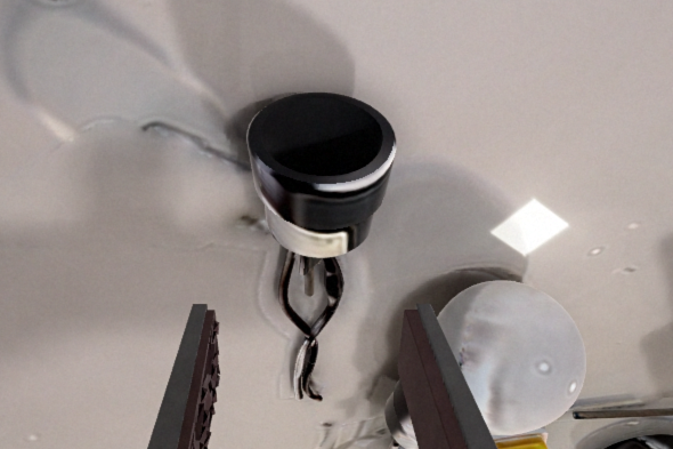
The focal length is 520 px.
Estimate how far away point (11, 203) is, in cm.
19.2
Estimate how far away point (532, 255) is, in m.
0.217
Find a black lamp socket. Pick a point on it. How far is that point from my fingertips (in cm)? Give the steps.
Where the fingertips would meet: at (310, 339), depth ≈ 12.8 cm
Black lamp socket: at (297, 149), depth ≈ 17.3 cm
Forward = object depth - fingertip depth = 17.3 - 12.8 = 4.5 cm
Right of the fingertips ≈ -0.2 cm
Down from the fingertips ≈ -4.8 cm
Straight-line distance = sqrt(forward^2 + right^2 + down^2) = sqrt(4.5^2 + (-0.2)^2 + (-4.8)^2) = 6.6 cm
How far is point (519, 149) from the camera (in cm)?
18.5
